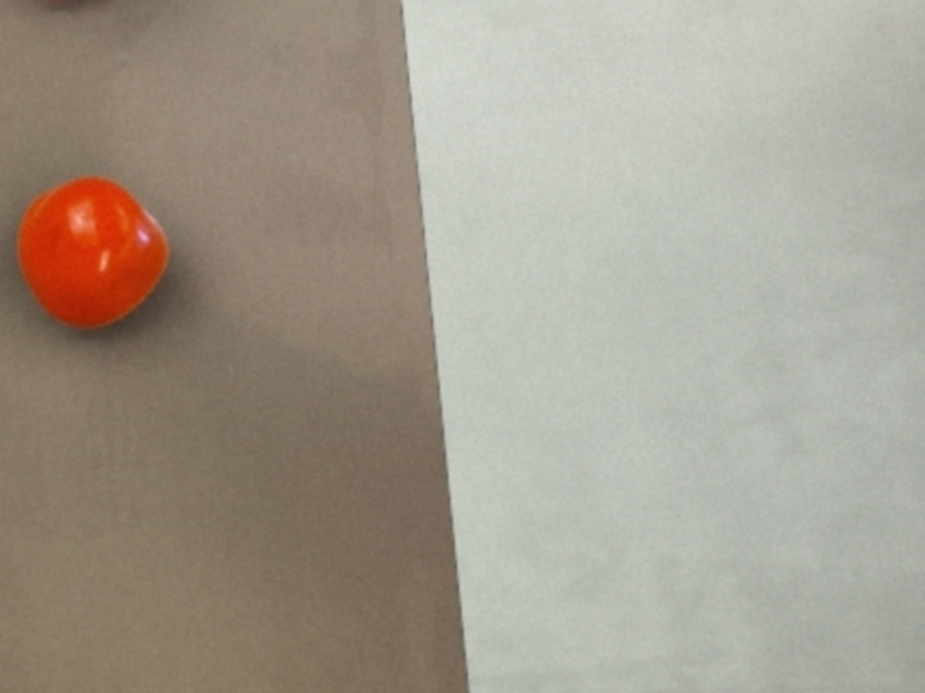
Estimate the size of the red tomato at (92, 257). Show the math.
Real size ~ 4.6 cm
Opposite edges: (34, 199), (138, 302)
Size in the image = sqrt((138 - 34)**2 + (302 - 199)**2) = 146 px
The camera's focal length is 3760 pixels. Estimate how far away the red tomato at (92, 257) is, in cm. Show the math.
Depth = focal length * real size / size in the image = 3760 * 4.6 / 146 = 118.5 cm
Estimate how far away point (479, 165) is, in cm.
215.6
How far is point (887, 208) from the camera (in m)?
2.141
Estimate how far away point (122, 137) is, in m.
1.191
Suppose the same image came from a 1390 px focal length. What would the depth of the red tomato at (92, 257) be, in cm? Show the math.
Depth = focal length * real size / size in the image = 1390 * 4.6 / 146 = 43.8 cm
